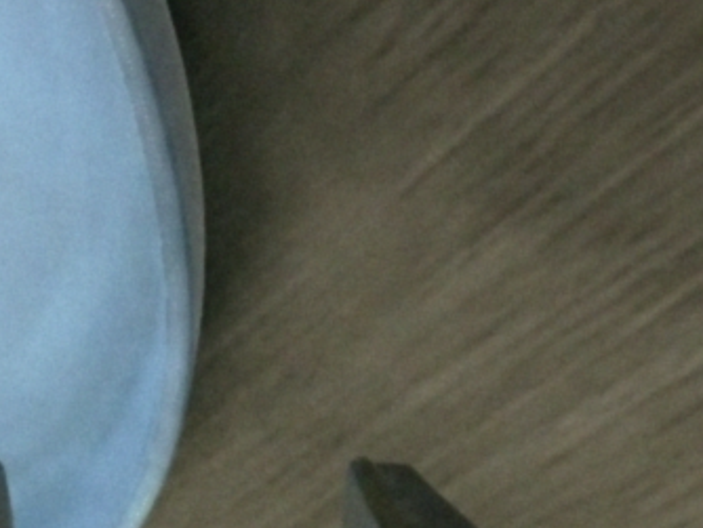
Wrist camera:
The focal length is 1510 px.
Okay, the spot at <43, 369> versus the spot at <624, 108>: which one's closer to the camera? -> spot at <624, 108>
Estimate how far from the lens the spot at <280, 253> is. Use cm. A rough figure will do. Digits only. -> 20
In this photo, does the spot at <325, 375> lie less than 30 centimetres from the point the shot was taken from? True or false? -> true
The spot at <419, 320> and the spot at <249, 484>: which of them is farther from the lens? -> spot at <249, 484>
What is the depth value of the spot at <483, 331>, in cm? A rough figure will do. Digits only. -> 19
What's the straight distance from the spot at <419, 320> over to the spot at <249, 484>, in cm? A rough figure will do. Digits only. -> 5
